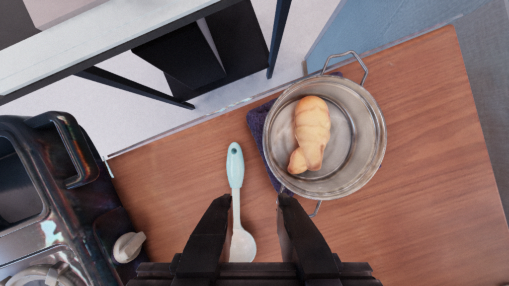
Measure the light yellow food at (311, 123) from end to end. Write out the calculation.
True size: about 6.7 cm
Edge pixels: (306, 170), (315, 96)
Size in pixels = sqrt((315 - 306)^2 + (170 - 96)^2) = 75 px
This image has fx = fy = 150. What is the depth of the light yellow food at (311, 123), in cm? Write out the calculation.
Distance from the camera = focal length * true size / size in pixels = 150 * 6.7 / 75 = 13.4 cm
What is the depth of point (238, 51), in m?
0.679
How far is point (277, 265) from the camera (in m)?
0.066
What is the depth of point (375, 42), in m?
0.370
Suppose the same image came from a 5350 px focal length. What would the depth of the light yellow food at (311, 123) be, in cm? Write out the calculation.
Distance from the camera = focal length * true size / size in pixels = 5350 * 6.7 / 75 = 477.9 cm
